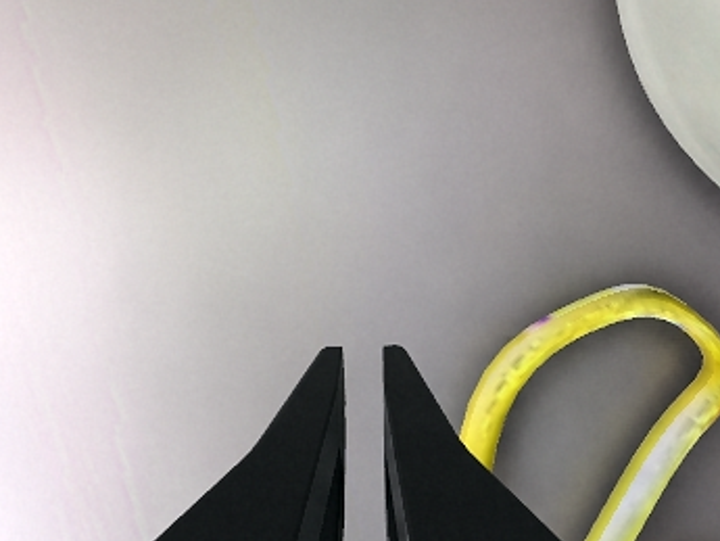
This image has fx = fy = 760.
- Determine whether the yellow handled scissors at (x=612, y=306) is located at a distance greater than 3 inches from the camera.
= yes
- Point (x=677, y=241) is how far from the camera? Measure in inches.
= 6.9
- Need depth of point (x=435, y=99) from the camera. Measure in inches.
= 6.8
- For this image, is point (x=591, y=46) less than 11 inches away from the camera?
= yes
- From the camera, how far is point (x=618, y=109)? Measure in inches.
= 6.8
